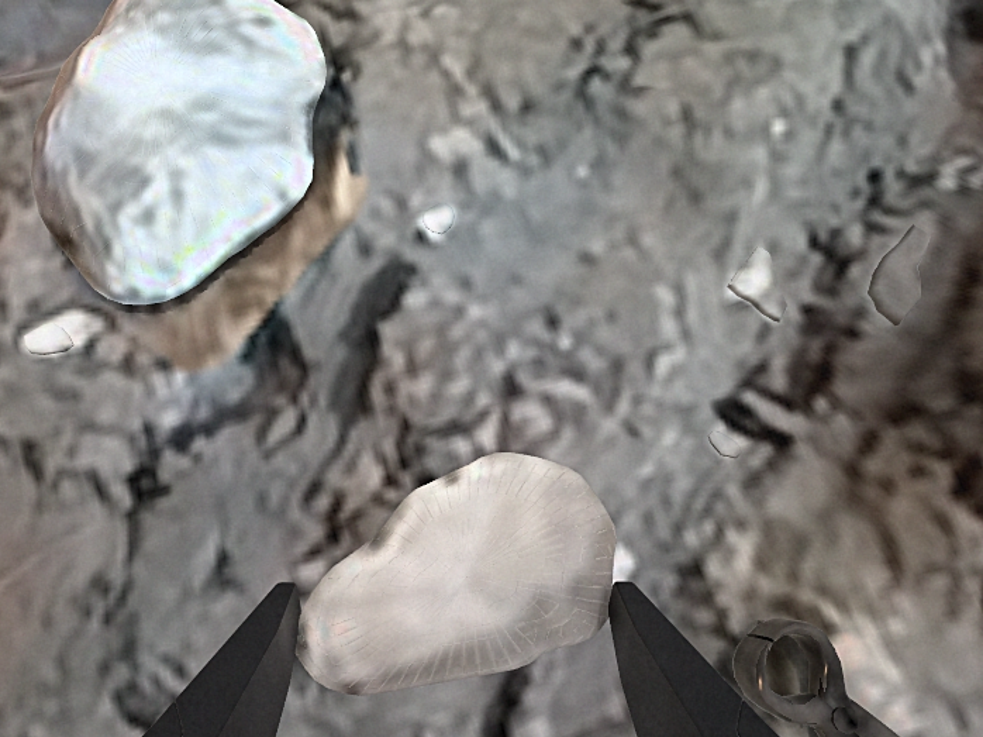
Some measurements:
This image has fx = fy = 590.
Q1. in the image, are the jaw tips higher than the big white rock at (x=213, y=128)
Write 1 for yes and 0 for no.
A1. 0

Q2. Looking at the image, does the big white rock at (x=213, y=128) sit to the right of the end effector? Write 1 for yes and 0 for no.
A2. 0

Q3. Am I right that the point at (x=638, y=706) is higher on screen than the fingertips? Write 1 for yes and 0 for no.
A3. 0

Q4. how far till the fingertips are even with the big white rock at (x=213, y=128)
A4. 5.4 inches

